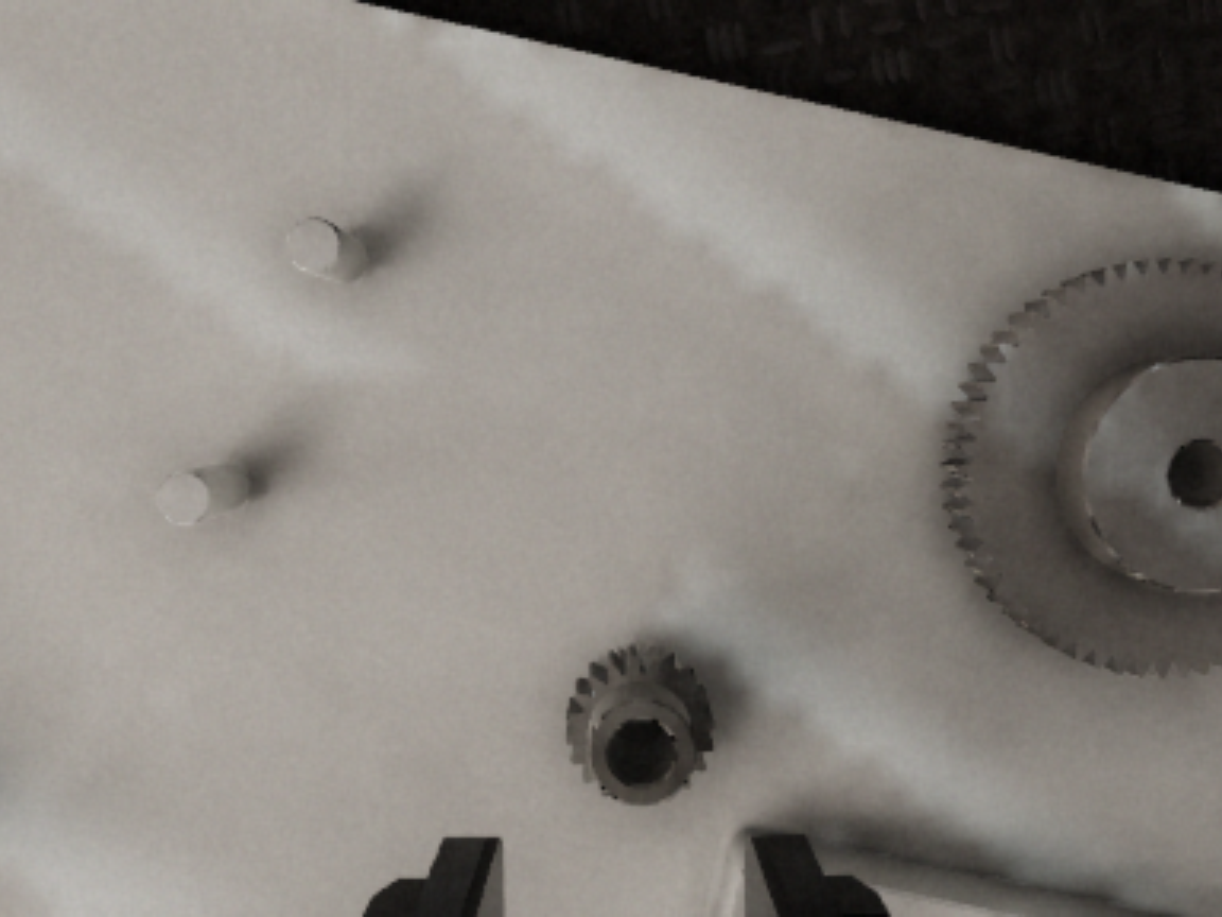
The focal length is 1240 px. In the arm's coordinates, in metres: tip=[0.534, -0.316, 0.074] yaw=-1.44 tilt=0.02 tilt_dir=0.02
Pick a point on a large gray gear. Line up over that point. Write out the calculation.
Large gray gear: at (1102, 514)
Going straight down, the gripper lands at: (620, 794)
Gap right in the image: about 0.067 m
Gap up in the image: about 0.046 m
Image right, in the arm's axes = (cos(yaw), sin(yaw)) = (cos(-1.44), sin(-1.44)) = (0.130, -0.991)
Image up, in the arm's axes = (-sin(yaw), cos(yaw)) = (0.991, 0.130)
Move = gap right * image right + gap up * image up = 0.067 * (0.130, -0.991) + 0.046 * (0.991, 0.130) = (0.054, -0.060) m
New position = tip + move = (0.534, -0.316) + (0.054, -0.060) = (0.588, -0.376) m
Distance to move = sqrt(0.054^2 + (-0.060)^2) = 0.081 m
Already lined up (within 0.02 m)? 0.081 >= 0.02, so no
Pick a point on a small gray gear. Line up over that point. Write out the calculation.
Small gray gear: at (622, 686)
Going straight down, the gripper lands at: (620, 794)
Gap right in the image: about 0.001 m
Gap up in the image: about 0.020 m
Image right, in the arm's axes = (cos(yaw), sin(yaw)) = (cos(-1.44), sin(-1.44)) = (0.130, -0.991)
Image up, in the arm's axes = (-sin(yaw), cos(yaw)) = (0.991, 0.130)
Move = gap right * image right + gap up * image up = 0.001 * (0.130, -0.991) + 0.020 * (0.991, 0.130) = (0.020, 0.002) m
New position = tip + move = (0.534, -0.316) + (0.020, 0.002) = (0.554, -0.314) m
Distance to move = sqrt(0.020^2 + 0.002^2) = 0.02010 m
Already lined up (within 0.02 m)? 0.02010 >= 0.02, so no
